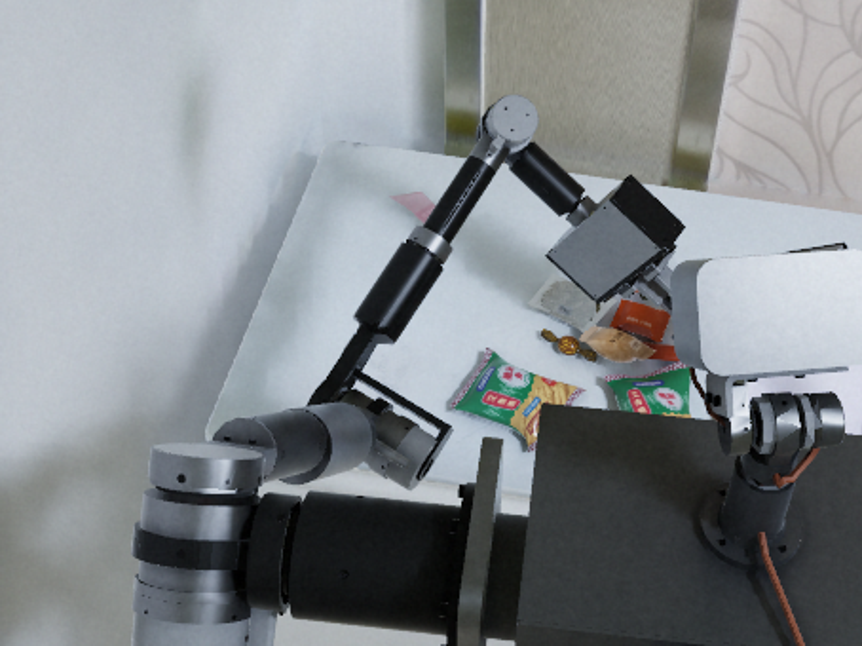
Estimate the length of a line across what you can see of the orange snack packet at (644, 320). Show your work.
Actual size ≈ 6.5 cm
Edges: (615, 311), (666, 327)
Size in the image = √((666 − 615)² + (327 − 311)²) = 53 px
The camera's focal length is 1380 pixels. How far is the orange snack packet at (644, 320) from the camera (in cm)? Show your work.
Depth = focal length × actual size / size in the image = 1380 × 6.5 / 53 = 169.2 cm
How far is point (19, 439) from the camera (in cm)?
136.1
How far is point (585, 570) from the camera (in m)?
0.903
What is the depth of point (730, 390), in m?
0.820
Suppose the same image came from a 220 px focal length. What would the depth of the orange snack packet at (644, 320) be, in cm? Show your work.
Depth = focal length × actual size / size in the image = 220 × 6.5 / 53 = 27.0 cm
